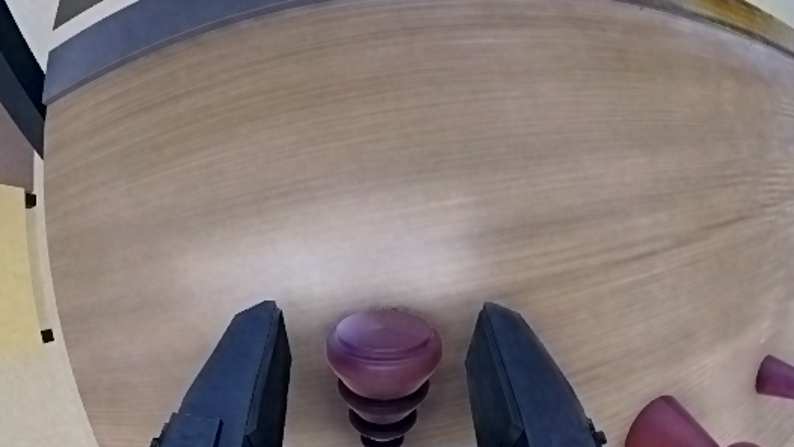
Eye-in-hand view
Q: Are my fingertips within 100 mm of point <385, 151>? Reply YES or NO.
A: YES
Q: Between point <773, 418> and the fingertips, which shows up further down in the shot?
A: In the shot, point <773, 418> appears further down.
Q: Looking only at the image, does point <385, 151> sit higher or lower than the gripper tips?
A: Point <385, 151> is higher in the image.
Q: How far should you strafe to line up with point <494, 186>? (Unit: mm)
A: 41 mm right, more or less.
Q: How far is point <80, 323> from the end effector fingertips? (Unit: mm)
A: About 129 mm.
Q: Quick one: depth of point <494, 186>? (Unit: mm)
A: It's roughly 120 mm from the lens.
